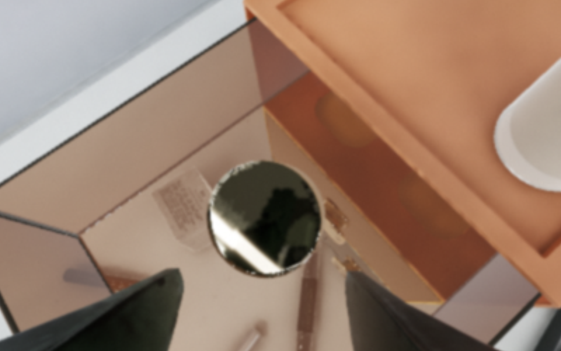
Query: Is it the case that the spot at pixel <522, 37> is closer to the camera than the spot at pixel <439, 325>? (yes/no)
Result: no
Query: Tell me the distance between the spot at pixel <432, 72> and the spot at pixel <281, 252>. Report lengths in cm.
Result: That's roughly 9.7 centimeters.
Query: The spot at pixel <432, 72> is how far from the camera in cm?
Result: 12.4 centimeters.
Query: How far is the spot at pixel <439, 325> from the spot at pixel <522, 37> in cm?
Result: approx 12.8 centimeters
